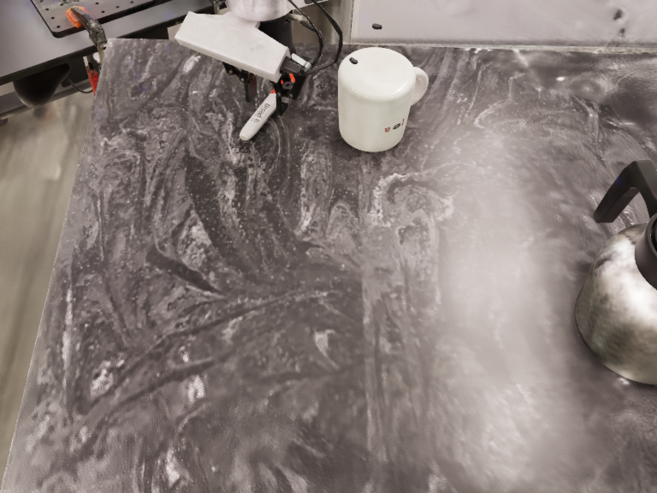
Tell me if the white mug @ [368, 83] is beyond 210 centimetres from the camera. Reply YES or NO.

NO

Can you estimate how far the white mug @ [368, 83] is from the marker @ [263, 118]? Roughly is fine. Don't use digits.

seventeen centimetres

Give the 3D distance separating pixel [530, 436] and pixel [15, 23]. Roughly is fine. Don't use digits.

one hundred four centimetres

